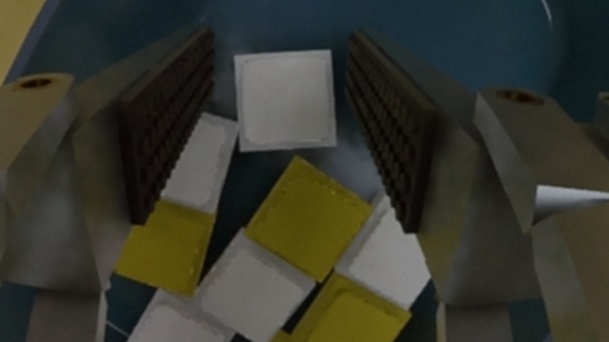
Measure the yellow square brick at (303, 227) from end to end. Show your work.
Physical size: about 3.1 cm
Opposite edges: (282, 259), (335, 180)
Size in pixels = sqrt((335 - 282)^2 + (259 - 180)^2) = 95 px
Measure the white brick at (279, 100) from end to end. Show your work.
Physical size: about 3.1 cm
Opposite edges: (236, 103), (333, 97)
Size in pixels = sqrt((333 - 236)^2 + (103 - 97)^2) = 97 px
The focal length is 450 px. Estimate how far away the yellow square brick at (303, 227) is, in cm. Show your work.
Depth = focal length * physical size / size in pixels = 450 * 3.1 / 95 = 14.7 cm
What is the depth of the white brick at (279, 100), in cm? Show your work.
Depth = focal length * physical size / size in pixels = 450 * 3.1 / 97 = 14.4 cm
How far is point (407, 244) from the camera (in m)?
0.14
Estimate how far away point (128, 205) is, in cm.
6.5
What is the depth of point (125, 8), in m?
0.12
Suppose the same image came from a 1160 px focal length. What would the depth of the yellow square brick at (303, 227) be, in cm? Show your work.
Depth = focal length * physical size / size in pixels = 1160 * 3.1 / 95 = 37.9 cm
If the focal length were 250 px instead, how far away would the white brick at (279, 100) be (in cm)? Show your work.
Depth = focal length * physical size / size in pixels = 250 * 3.1 / 97 = 8.0 cm
